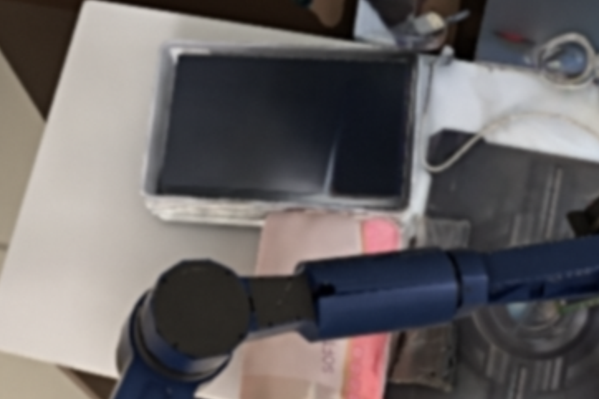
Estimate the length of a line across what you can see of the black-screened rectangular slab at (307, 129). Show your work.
Real size: about 24.2 cm
Edges: (169, 121), (408, 135)
Apparent size = sqrt((408 - 169)^2 + (135 - 121)^2) = 239 px
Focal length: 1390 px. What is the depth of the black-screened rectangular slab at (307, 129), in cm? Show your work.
Distance from the camera = focal length * real size / apparent size = 1390 * 24.2 / 239 = 140.7 cm
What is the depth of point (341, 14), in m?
1.571
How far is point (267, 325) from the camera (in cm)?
97.3
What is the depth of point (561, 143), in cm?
142.9
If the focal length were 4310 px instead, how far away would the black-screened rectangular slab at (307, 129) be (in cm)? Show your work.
Distance from the camera = focal length * real size / apparent size = 4310 * 24.2 / 239 = 436.4 cm
